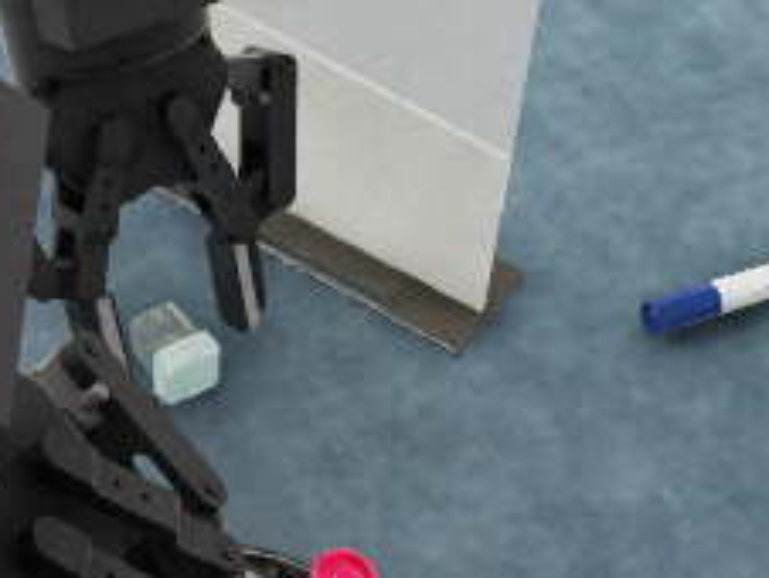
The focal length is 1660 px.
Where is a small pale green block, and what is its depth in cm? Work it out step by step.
Location: (195, 365)
Opposite edges: (153, 384), (217, 352)
Apparent size = sqrt((217 - 153)^2 + (384 - 352)^2) = 72 px
Actual size ≈ 2.8 cm
Distance = focal length * actual size / apparent size = 1660 * 2.8 / 72 = 64.6 cm
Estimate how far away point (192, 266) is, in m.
0.717
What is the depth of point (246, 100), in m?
0.627
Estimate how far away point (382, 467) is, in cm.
64.5
